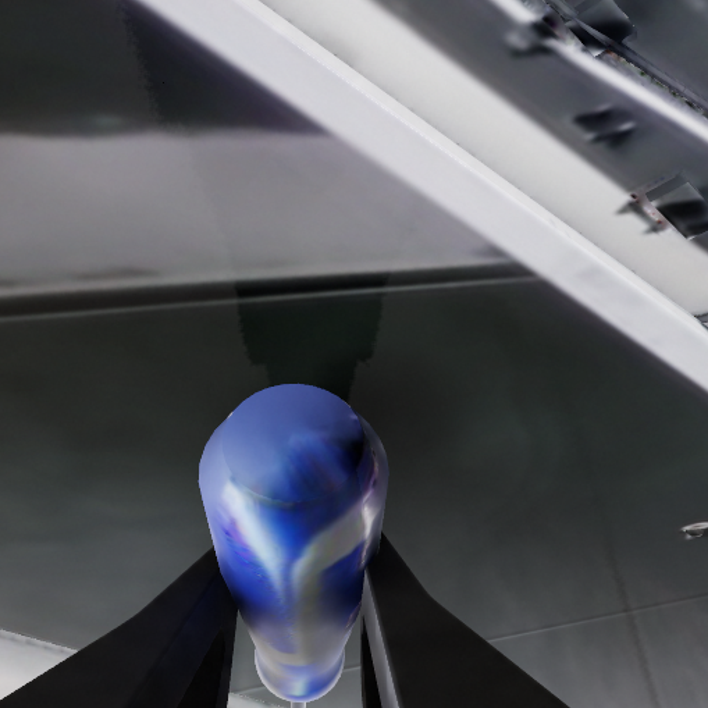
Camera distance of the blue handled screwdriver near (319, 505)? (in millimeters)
The blue handled screwdriver near (319, 505) sits about 90 mm away.
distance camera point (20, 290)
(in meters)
Looks like 0.122 m.
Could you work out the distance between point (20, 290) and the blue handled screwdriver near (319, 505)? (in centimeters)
About 6.7 cm, straight-line.
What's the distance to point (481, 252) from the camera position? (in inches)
I'd estimate 4.6 in.
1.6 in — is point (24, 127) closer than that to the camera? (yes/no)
No.
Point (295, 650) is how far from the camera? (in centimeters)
12.2 cm, roughly.
